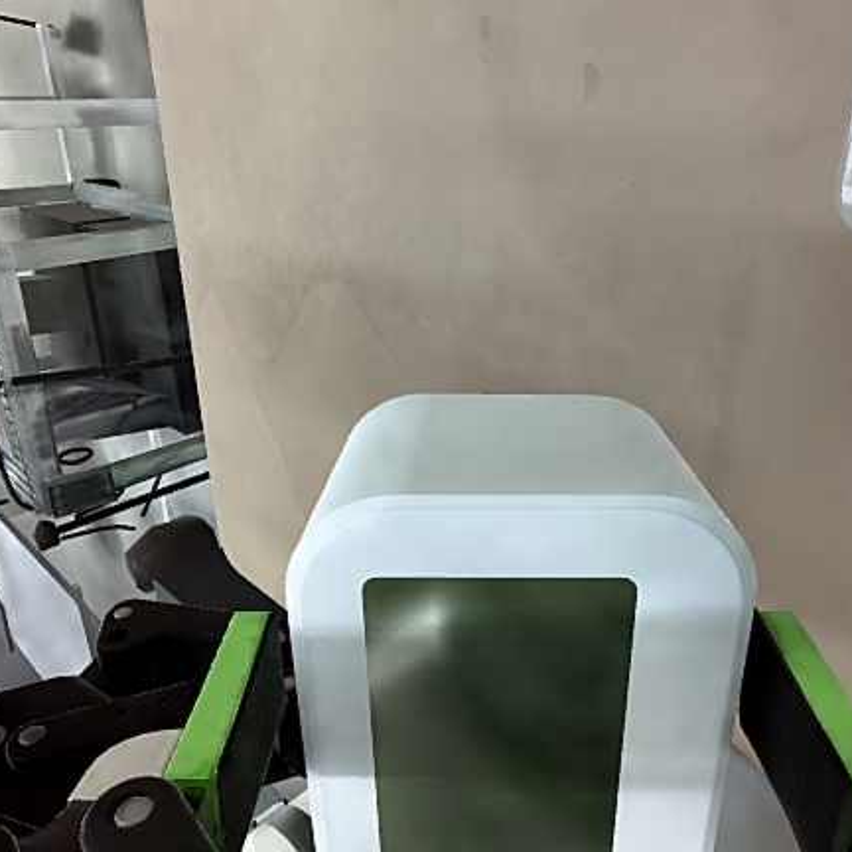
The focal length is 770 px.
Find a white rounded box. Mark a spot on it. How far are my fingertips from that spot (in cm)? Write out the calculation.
Where the fingertips would meet: pixel (507, 609), depth ≈ 15.3 cm
White rounded box: pixel (533, 639), depth ≈ 11.9 cm
Forward = object depth - fingertip depth = 11.9 - 15.3 = -3.4 cm
Right of the fingertips ≈ 0.2 cm
Down from the fingertips ≈ -0.3 cm
Distance = √(forward² + right² + down²) = √((-3.4)² + 0.2² + (-0.3)²) = 3.4 cm
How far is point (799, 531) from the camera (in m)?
0.298
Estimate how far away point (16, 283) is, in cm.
157.6
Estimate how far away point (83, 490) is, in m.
1.744
